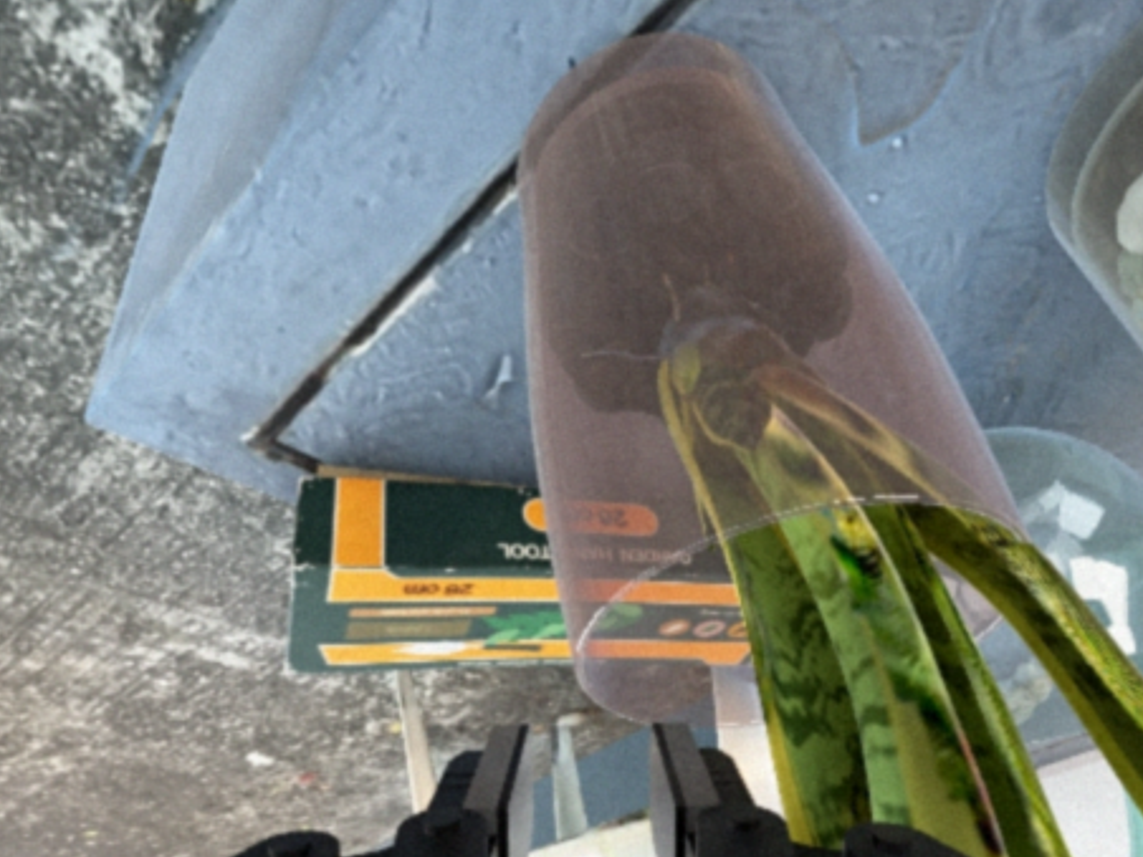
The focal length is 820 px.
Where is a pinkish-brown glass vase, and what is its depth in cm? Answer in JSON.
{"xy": [666, 403], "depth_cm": 16.7}
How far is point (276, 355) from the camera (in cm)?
34.1
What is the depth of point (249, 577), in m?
0.97
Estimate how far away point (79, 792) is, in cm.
138.2
